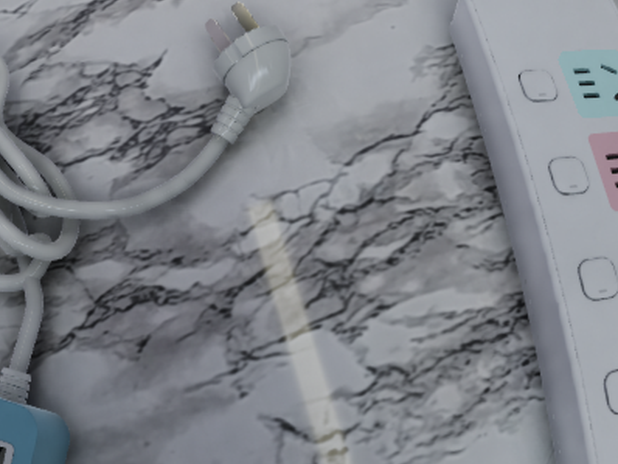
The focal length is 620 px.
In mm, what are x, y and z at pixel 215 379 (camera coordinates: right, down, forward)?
(-35, 56, 226)

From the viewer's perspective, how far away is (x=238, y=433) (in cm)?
21.9

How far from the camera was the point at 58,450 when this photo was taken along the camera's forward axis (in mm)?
205

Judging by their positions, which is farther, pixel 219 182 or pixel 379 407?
pixel 219 182

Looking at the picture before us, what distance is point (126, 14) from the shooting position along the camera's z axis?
0.291 m

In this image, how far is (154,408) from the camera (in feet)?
0.727

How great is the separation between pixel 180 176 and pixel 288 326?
2.92 inches

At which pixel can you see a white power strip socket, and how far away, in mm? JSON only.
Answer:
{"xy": [553, 48], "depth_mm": 245}

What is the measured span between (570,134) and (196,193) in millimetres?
155

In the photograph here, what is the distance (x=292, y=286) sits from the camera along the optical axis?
0.239 meters

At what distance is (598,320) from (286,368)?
11.6 centimetres

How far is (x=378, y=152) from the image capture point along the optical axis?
0.855 ft

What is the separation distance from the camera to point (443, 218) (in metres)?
0.250

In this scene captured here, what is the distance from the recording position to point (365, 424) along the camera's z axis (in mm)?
220

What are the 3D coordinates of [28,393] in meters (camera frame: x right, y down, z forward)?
(-0.111, 0.065, 0.223)

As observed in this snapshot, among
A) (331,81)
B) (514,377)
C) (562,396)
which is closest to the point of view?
(562,396)

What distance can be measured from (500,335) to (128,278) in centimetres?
15.0

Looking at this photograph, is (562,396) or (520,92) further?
(520,92)
